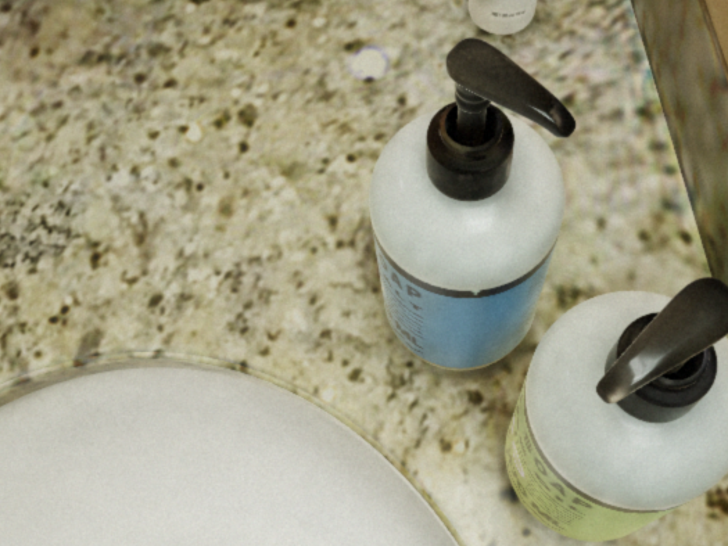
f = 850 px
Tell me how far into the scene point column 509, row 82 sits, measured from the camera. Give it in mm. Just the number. 218
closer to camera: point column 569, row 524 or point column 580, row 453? point column 580, row 453
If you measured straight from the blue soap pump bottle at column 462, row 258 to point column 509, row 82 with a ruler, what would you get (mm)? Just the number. 69
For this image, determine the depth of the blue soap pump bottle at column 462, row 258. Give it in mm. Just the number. 270
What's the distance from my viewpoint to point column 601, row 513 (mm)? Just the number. 268
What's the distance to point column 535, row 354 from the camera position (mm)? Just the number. 263
